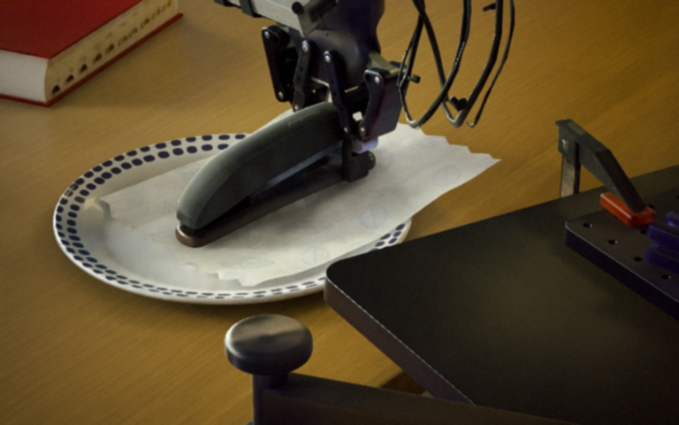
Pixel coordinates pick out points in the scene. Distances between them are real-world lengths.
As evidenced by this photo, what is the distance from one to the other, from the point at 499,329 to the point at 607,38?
0.688 m

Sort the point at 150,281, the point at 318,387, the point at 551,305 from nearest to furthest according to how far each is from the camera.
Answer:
the point at 318,387, the point at 551,305, the point at 150,281

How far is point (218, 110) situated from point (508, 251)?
0.471 metres

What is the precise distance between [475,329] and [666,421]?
0.437 feet

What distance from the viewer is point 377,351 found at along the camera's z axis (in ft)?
3.991

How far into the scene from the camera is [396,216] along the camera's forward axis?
53.04 inches

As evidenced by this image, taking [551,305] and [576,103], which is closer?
[551,305]

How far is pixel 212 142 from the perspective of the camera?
1.468m

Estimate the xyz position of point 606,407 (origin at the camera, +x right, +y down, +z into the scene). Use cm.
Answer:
(14.5, 10.6, 99.8)

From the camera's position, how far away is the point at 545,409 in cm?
99.6

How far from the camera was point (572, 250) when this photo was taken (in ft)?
3.785

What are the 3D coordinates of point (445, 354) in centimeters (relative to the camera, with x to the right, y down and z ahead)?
(6.0, 8.0, 104.4)

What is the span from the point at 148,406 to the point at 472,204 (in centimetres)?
35.3

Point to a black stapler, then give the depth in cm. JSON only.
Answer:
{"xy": [260, 168], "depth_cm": 134.6}

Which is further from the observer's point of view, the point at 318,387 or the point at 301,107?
the point at 301,107

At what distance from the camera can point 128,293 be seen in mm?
1286

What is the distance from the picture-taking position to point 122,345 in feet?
4.018

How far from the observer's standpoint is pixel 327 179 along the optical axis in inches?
54.90
